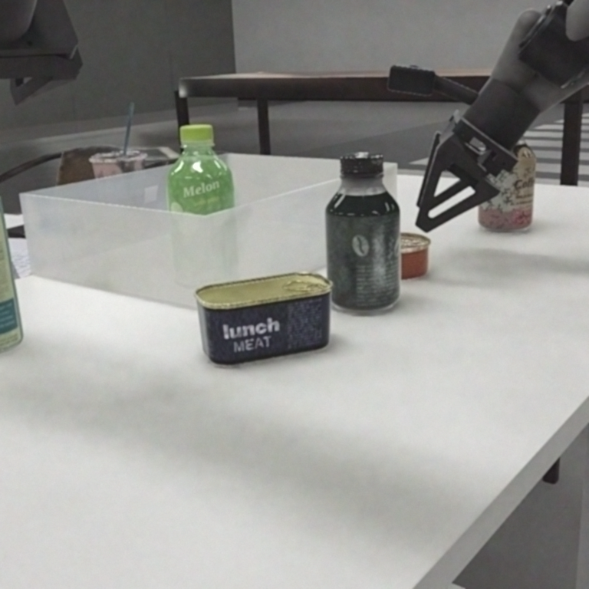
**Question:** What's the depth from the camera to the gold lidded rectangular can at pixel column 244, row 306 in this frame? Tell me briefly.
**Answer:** Depth: 57.3 cm.

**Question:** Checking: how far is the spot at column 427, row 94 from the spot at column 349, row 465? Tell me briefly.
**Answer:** It's about 41.3 cm.

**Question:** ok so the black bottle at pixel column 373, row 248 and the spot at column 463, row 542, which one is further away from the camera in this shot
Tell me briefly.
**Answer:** the black bottle at pixel column 373, row 248

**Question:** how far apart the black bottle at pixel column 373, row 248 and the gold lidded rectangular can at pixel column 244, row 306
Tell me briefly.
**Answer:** 14.6 cm

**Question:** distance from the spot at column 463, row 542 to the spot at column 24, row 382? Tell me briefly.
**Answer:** Best guess: 34.2 cm.

